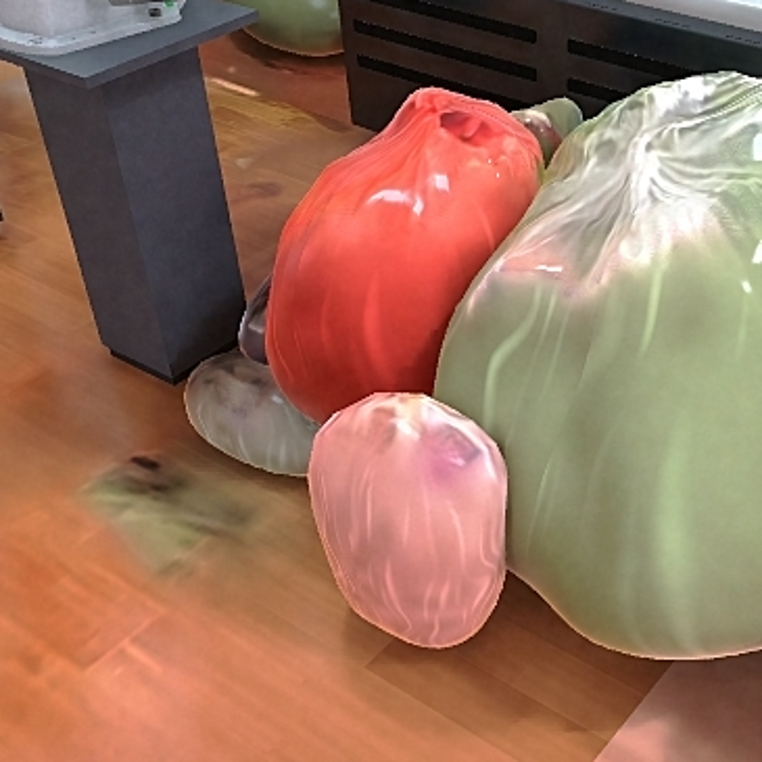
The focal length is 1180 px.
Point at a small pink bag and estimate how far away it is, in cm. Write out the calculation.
Pixel: (422, 520)
Edges: (315, 519), (504, 519)
Apparent size = 504 - 315 = 189 px
Real size ~ 17.6 cm
Distance from the camera = focal length * real size / apparent size = 1180 * 17.6 / 189 = 109.9 cm
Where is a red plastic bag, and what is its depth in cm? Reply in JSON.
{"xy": [424, 247], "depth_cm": 112.5}
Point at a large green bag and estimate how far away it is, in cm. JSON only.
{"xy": [660, 272], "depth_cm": 97.1}
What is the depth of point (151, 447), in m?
1.402
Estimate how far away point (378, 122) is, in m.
2.012
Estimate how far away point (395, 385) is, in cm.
119.7
